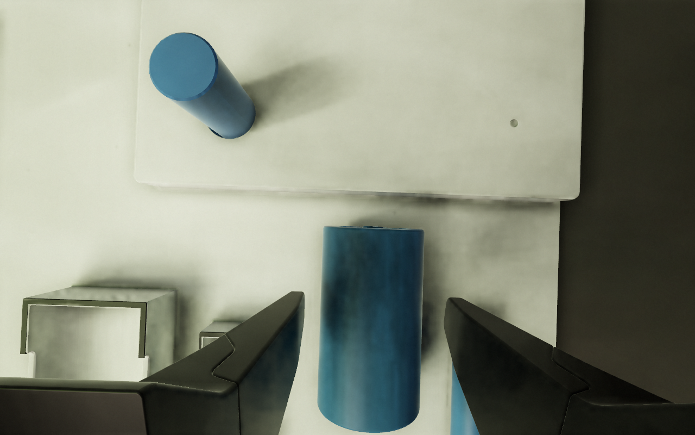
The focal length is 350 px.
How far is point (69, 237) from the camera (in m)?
0.129
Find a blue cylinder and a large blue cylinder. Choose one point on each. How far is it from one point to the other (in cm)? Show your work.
Blue cylinder: pixel (195, 70), depth: about 8.1 cm
Large blue cylinder: pixel (363, 345), depth: about 9.8 cm
Offset across the image: about 8.1 cm
Depth offset = 9.8 - 8.1 = 1.7 cm
Total distance = sqrt(offset across the image^2 + depth offset^2) = sqrt(8.1^2 + 1.7^2) = 8.3 cm
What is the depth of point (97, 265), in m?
0.129
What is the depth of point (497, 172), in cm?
11.8
